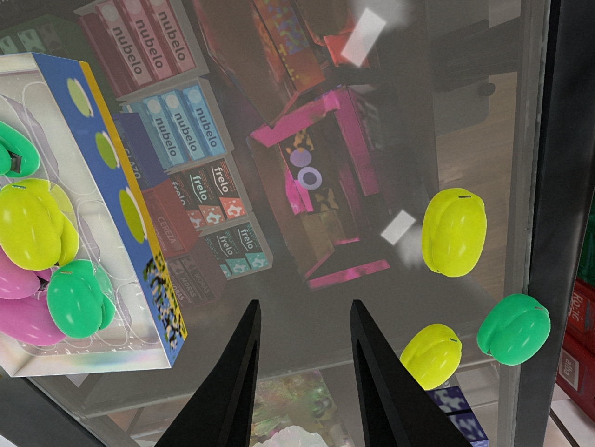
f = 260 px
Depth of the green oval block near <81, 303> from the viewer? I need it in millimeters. The depth is 167 millimeters.
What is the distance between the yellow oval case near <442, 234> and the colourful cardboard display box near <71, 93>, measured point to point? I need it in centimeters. roughly 20.7 centimeters
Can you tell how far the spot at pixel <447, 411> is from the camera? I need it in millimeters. Roughly 230 millimeters.
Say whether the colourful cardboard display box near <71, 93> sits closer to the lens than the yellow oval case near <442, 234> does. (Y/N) Y
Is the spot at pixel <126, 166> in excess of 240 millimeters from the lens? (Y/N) N
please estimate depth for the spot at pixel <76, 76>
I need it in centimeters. That's 12.6 centimeters.
